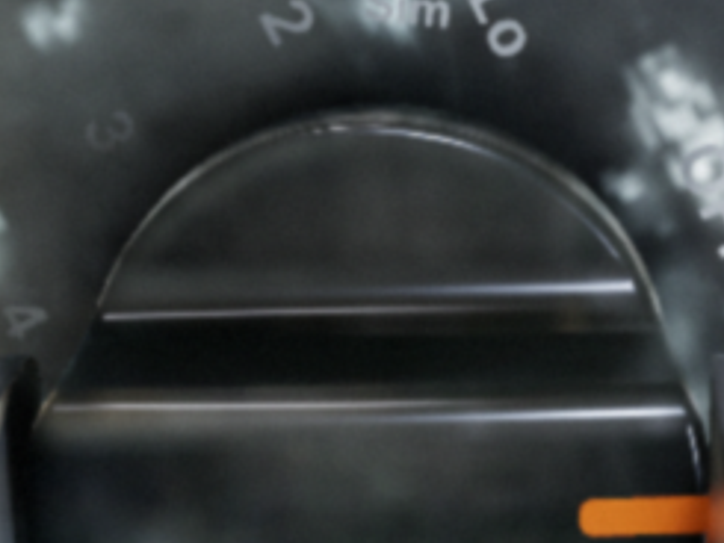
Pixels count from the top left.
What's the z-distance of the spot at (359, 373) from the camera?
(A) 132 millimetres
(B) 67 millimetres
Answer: A
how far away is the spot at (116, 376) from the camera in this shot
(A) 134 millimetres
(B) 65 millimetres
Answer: A
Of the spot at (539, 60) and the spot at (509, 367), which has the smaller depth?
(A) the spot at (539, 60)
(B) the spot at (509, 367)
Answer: B
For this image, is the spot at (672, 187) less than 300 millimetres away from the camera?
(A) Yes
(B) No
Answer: A
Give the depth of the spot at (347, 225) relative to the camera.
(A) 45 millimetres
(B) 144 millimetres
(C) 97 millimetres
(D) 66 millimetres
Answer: B
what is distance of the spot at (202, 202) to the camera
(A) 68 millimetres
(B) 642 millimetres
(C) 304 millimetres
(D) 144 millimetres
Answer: D
